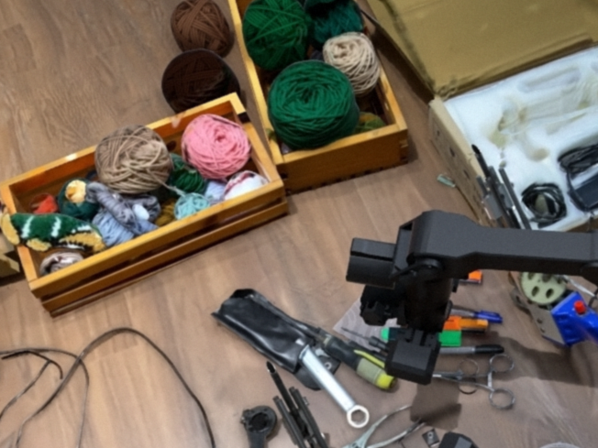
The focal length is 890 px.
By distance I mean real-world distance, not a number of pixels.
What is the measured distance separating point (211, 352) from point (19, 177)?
43.0 centimetres

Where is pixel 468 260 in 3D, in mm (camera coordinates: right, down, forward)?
(193, 42, 1011)

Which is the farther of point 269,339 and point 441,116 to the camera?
point 441,116

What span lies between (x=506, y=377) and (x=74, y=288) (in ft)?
2.185

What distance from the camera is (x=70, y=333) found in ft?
4.590

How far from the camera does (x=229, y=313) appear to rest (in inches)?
53.24

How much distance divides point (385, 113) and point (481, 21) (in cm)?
26.1

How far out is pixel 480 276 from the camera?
4.438 ft

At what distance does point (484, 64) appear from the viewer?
1.493m

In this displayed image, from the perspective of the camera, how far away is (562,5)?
1.585 metres

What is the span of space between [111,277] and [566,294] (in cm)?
68.9

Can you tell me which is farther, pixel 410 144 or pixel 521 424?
pixel 410 144

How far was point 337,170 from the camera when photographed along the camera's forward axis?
146.8cm

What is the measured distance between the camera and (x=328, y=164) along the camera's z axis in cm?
144.8

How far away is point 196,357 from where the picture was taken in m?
1.352

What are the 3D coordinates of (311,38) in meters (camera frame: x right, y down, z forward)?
(0.021, -0.316, 1.520)
